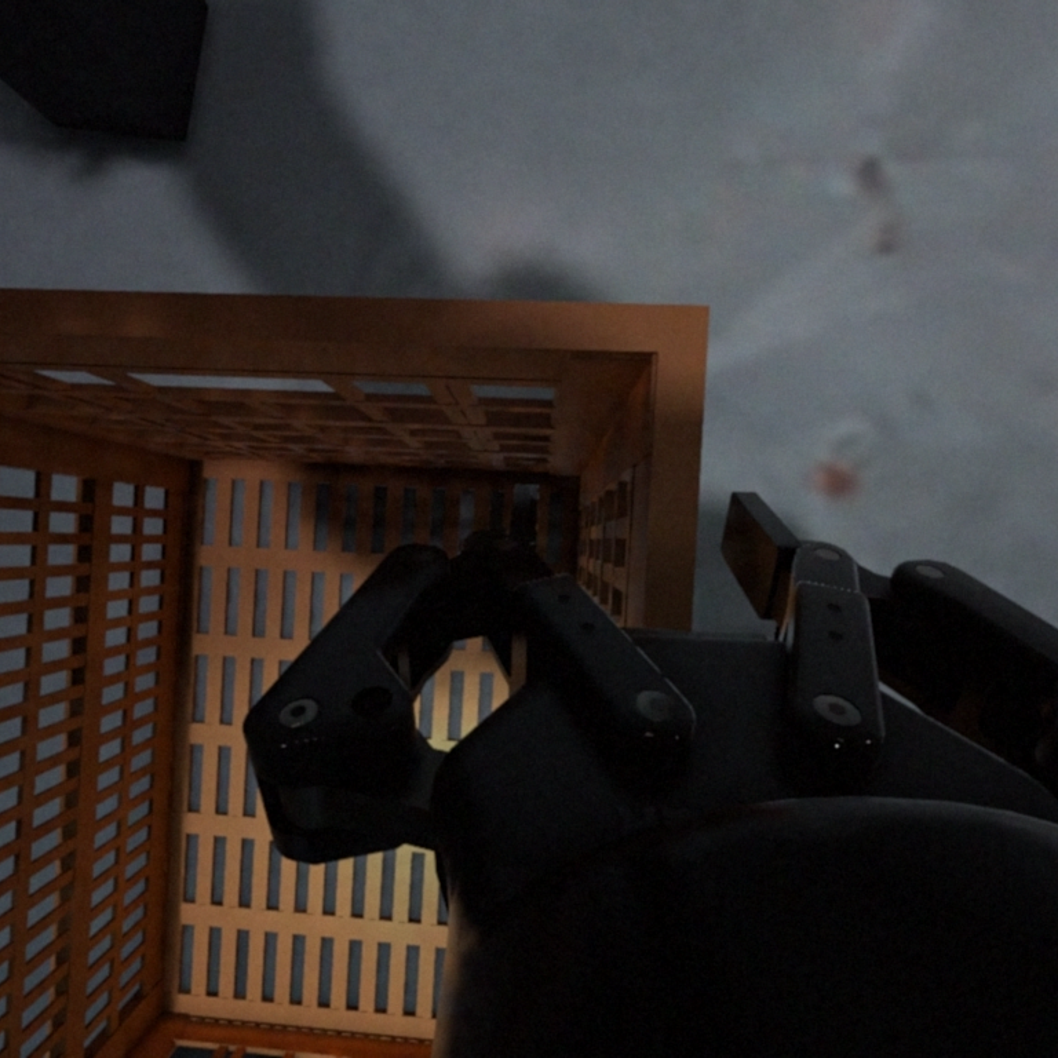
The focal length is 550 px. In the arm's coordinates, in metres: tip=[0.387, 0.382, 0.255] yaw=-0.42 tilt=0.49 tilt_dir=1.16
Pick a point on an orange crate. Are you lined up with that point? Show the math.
Orange crate: at (588, 448)
Going straight down, the gripper lands at: (577, 529)
Gap right in the image ≈ -0.003 m
Gap up in the image ≈ 0.040 m
Image right, in the arm's axes = (cos(yaw), sin(yaw)) = (cos(-0.42), sin(-0.42)) = (0.913, -0.408)
Image up, in the arm's axes = (-sin(yaw), cos(yaw)) = (0.408, 0.913)
Move = gap right × image right + gap up × image up = -0.003 × (0.913, -0.408) + 0.040 × (0.408, 0.913) = (0.014, 0.038) m
Goal = tip + move = (0.387, 0.382) + (0.014, 0.038) = (0.401, 0.420) m
Length of the move = √(0.014² + 0.038²) = 0.040 m
Lined up (within 0.02 m)? 0.040 ≥ 0.02, so no
